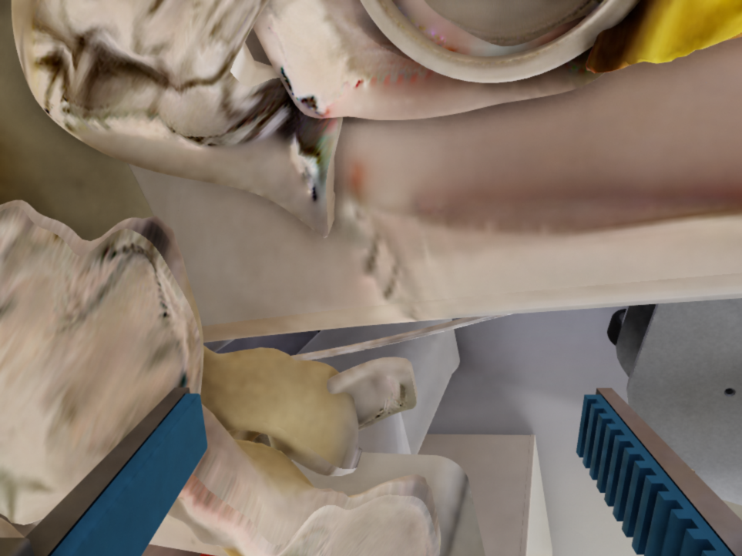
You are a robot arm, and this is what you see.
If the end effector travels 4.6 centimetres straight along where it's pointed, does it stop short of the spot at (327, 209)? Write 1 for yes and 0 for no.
1
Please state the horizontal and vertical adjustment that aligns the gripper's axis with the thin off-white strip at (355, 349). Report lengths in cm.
2.3 centimetres to the left, 5.6 centimetres down
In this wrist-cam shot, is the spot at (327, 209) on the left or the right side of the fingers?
left
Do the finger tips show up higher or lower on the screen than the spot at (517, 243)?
lower
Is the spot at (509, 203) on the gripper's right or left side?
right
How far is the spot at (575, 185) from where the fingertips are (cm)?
11.5 centimetres
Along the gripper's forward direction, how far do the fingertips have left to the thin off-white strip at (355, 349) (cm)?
16.2 centimetres
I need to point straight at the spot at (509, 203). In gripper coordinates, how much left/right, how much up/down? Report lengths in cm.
4.6 centimetres to the right, 4.2 centimetres up
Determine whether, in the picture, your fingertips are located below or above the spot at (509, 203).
below
